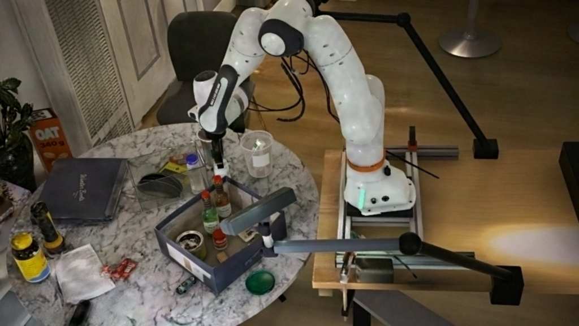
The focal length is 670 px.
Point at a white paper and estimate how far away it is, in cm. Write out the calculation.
Pixel: (82, 281)
Endpoints: (59, 284), (102, 265)
Span in pixels = √((102 - 59)² + (284 - 265)²) = 47 px
True span ≈ 13.9 cm
Distance from the camera = focal length · true span / span in pixels = 670 · 13.9 / 47 = 198.1 cm
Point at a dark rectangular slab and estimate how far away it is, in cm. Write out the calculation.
Pixel: (87, 201)
Endpoints: (41, 191), (120, 191)
Span in pixels = 120 - 41 = 79 px
True span ≈ 27.9 cm
Distance from the camera = focal length · true span / span in pixels = 670 · 27.9 / 79 = 236.6 cm
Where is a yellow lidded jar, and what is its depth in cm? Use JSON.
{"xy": [33, 266], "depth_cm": 202.9}
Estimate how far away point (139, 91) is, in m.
3.935
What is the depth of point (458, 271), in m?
1.920
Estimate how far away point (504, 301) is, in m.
1.875
